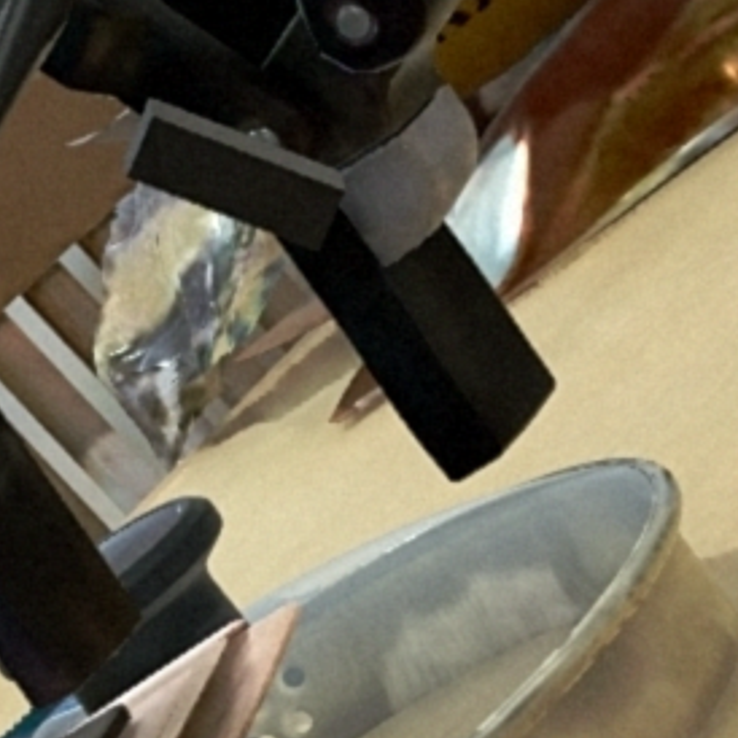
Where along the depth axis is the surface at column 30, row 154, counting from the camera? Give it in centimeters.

175.5 centimetres

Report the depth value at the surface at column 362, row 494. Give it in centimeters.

118.3 centimetres

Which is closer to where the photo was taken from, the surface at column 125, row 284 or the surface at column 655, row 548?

the surface at column 655, row 548

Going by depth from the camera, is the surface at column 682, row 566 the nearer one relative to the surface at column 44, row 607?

nope

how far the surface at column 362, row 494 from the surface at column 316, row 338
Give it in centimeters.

27.4 centimetres

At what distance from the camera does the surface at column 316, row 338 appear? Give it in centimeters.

145.4 centimetres

